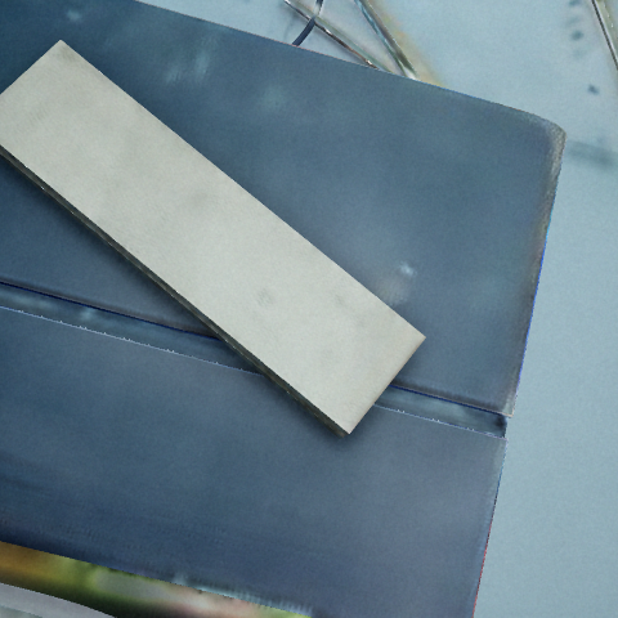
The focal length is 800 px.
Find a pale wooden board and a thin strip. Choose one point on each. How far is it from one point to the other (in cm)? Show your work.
Pale wooden board: pixel (196, 201), depth ~ 40.2 cm
Thin strip: pixel (604, 16), depth ~ 137.3 cm
Offset across the image ~ 68.7 cm
Depth offset = 137.3 - 40.2 = 97.1 cm
Distance = sqrt(offset across the image**2 + depth offset**2) = sqrt(68.7**2 + 97.1**2) = 118.9 cm
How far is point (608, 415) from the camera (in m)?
1.24
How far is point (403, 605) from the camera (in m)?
0.40
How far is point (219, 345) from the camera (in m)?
0.43
